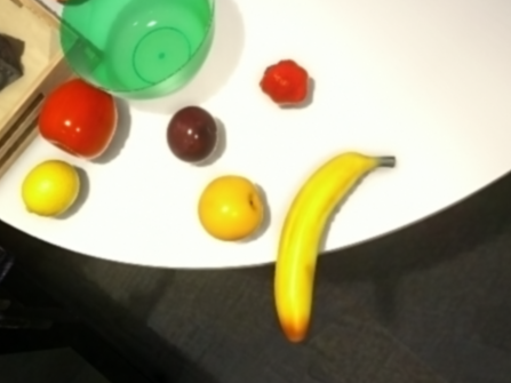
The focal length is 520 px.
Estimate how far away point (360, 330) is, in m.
1.136
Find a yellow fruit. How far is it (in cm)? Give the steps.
Pixel: (229, 214)
Endpoints: (230, 174), (230, 240)
Apparent span = 240 - 174 = 66 px
Real span ≈ 5.9 cm
Distance from the camera = focal length · real span / apparent span = 520 · 5.9 / 66 = 46.5 cm
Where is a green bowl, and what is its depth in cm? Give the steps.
Pixel: (166, 29)
Endpoints: (60, 20), (214, 20)
Apparent span = 214 - 60 = 154 px
Real span ≈ 15.0 cm
Distance from the camera = focal length · real span / apparent span = 520 · 15.0 / 154 = 50.6 cm
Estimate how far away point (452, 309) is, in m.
1.095
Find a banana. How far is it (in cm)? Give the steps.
Pixel: (314, 190)
Endpoints: (277, 310), (359, 153)
Apparent span = √((359 - 277)² + (310 - 153)²) = 177 px
Real span ≈ 15.4 cm
Distance from the camera = focal length · real span / apparent span = 520 · 15.4 / 177 = 45.2 cm
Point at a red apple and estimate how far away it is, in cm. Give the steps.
Pixel: (69, 117)
Endpoints: (45, 100), (111, 136)
Apparent span = √((111 - 45)² + (136 - 100)²) = 75 px
Real span ≈ 7.2 cm
Distance from the camera = focal length · real span / apparent span = 520 · 7.2 / 75 = 49.9 cm
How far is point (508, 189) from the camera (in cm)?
111.1
